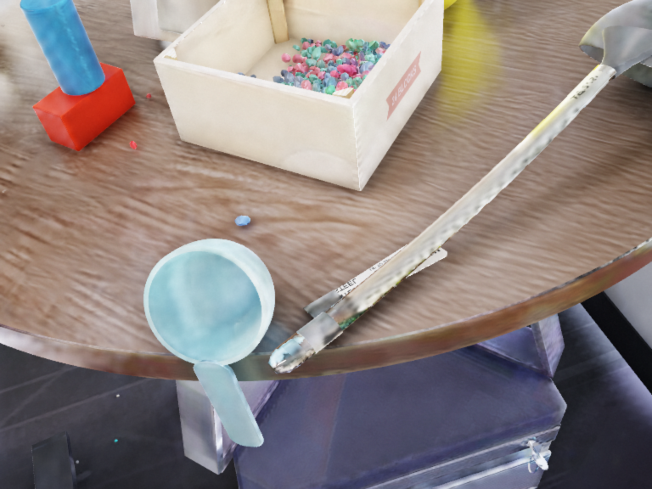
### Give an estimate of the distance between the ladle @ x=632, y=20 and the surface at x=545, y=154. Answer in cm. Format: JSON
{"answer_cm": 8.2}

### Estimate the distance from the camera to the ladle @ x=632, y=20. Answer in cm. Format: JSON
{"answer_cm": 33.5}

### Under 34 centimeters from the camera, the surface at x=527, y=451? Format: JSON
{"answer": false}

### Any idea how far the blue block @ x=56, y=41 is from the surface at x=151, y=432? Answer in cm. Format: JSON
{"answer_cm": 117.4}

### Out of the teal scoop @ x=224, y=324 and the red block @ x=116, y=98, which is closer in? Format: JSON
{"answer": "teal scoop"}

